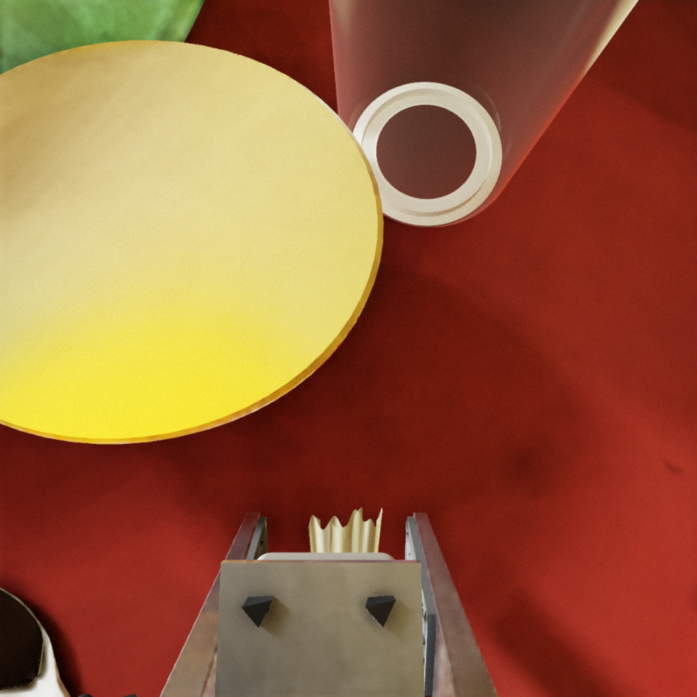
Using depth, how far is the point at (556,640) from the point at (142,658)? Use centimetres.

14.9cm

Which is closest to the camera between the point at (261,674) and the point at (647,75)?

the point at (261,674)

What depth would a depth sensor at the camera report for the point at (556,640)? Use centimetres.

19.4cm

